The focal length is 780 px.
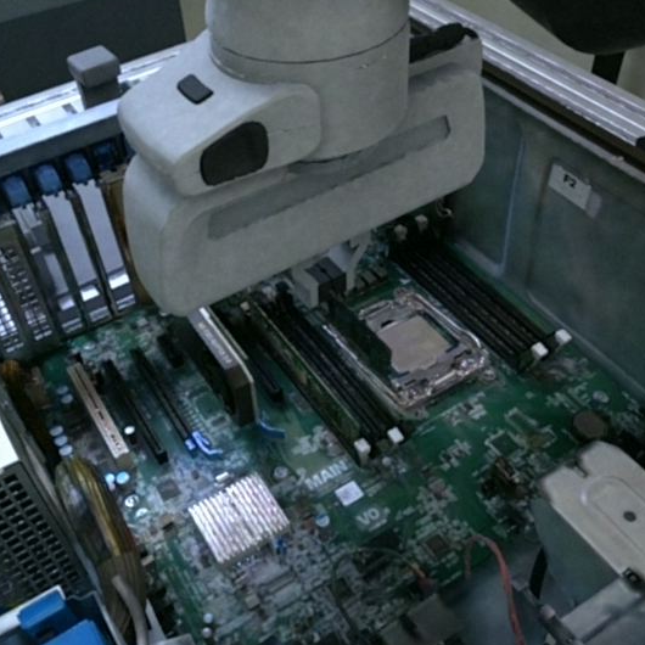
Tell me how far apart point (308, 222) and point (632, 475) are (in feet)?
0.635

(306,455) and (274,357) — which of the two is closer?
(306,455)

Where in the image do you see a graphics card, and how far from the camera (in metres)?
(203, 340), 0.445 metres

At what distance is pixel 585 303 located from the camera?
1.639ft

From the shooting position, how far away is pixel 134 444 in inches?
18.99

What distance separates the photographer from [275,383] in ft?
1.631

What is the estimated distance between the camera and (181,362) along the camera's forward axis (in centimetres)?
52.3

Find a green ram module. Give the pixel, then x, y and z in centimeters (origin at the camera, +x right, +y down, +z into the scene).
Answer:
(340, 419), at (1.0, 5.8, 46.6)

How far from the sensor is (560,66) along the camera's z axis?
823 mm

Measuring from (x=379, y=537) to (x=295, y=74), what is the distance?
24.8 centimetres

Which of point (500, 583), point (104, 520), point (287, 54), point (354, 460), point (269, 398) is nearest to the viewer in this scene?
point (287, 54)

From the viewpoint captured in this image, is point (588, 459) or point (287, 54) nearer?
point (287, 54)

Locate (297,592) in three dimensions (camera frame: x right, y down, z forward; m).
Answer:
(-0.013, 0.143, 0.413)

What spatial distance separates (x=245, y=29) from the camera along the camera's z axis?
0.307 metres

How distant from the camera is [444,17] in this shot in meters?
0.914

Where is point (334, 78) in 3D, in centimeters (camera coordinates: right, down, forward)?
(0.5, -9.8, 31.4)

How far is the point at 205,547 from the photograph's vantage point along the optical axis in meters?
0.433

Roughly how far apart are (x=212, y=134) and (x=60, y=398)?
26.5 cm

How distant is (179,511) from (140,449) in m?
0.053
